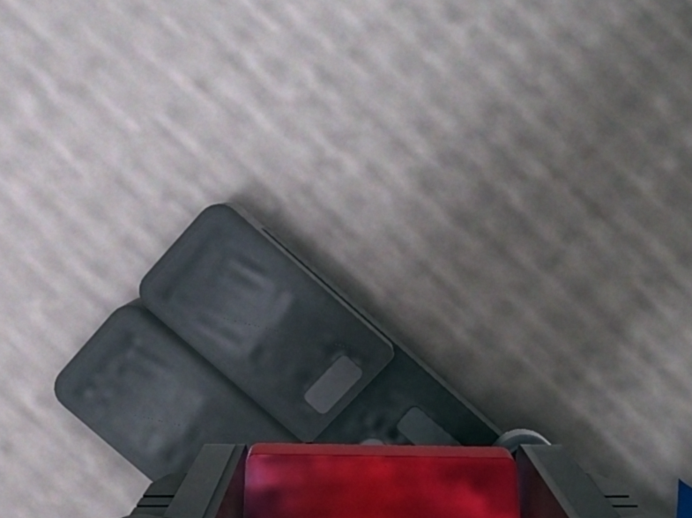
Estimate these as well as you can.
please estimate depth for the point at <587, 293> 22.7 cm.
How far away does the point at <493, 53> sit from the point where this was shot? 22.3 cm.
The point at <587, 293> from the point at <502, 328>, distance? 2.2 cm.
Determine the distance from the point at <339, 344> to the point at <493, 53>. 7.9 cm.
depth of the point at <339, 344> 20.3 cm.
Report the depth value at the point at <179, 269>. 20.2 cm.
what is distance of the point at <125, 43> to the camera 22.3 cm.
